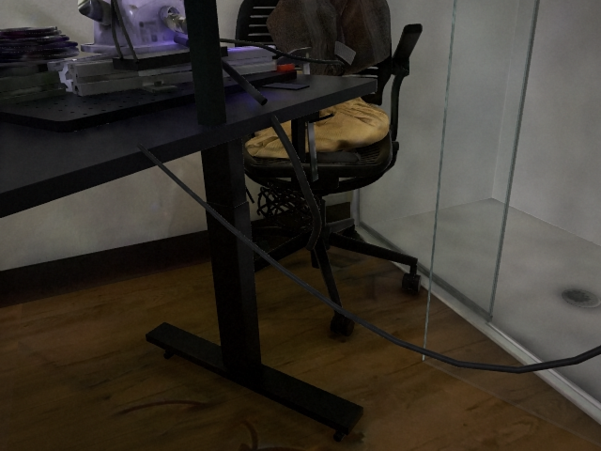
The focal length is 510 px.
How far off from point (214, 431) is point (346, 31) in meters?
1.168

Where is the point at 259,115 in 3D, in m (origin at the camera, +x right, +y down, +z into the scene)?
(-0.050, -0.135, 0.623)

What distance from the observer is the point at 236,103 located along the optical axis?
69.6 cm

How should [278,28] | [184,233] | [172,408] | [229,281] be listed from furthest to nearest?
[184,233] > [278,28] > [172,408] > [229,281]

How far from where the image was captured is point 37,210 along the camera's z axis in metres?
1.568

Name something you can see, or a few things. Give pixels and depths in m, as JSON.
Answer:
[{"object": "loose cord", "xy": [274, 123], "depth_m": 0.641}]

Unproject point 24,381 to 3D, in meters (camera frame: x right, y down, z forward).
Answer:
(-0.707, 0.399, 1.306)

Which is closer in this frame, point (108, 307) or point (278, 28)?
point (278, 28)

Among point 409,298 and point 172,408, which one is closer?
point 172,408

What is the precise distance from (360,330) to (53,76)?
1041mm

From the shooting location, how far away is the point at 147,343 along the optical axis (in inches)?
56.46

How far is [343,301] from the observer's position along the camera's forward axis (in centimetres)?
160.3

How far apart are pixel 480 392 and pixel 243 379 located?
568 millimetres

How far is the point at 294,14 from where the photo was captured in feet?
4.871

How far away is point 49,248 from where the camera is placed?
1.624m

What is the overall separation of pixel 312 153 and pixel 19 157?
61.1 cm

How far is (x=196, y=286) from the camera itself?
5.616 feet

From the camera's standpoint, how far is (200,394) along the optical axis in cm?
124.5
